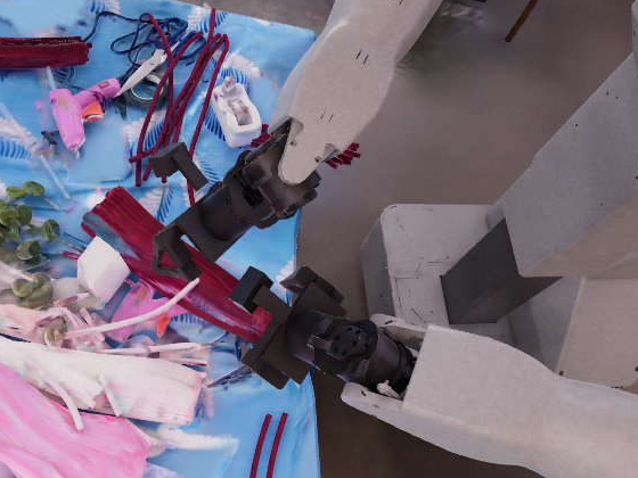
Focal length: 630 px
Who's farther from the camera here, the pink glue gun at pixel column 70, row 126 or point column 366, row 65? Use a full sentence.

Of the pair the pink glue gun at pixel column 70, row 126 and point column 366, row 65, the one farther out is the pink glue gun at pixel column 70, row 126.

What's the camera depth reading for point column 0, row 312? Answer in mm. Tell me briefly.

Point column 0, row 312 is at a depth of 744mm.

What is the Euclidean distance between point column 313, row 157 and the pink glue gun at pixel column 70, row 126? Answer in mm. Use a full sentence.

Going straight from point column 313, row 157 to the pink glue gun at pixel column 70, row 126 covers 444mm.

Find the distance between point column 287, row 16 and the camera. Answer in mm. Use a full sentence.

Relative to the camera, point column 287, row 16 sits at a depth of 2070mm.

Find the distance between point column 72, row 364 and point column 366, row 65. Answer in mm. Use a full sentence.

A straight line from point column 72, row 364 to point column 366, row 65 would be 473mm long.

